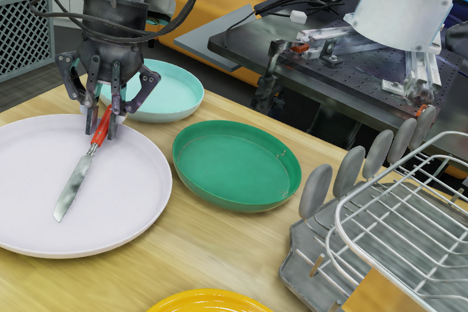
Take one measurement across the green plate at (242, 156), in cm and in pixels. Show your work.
Real size ≈ 18.3 cm
Opposite edges: (172, 145), (298, 187)
Size in the image = √((298 − 172)² + (187 − 145)²) = 133 px
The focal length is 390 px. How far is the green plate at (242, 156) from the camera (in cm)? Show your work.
Depth = focal length × real size ÷ size in the image = 390 × 18.3 ÷ 133 = 53.7 cm
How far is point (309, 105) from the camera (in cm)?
130.5
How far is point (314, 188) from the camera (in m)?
0.357
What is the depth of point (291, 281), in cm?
40.3
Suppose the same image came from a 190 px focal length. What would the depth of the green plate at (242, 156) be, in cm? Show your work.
Depth = focal length × real size ÷ size in the image = 190 × 18.3 ÷ 133 = 26.1 cm
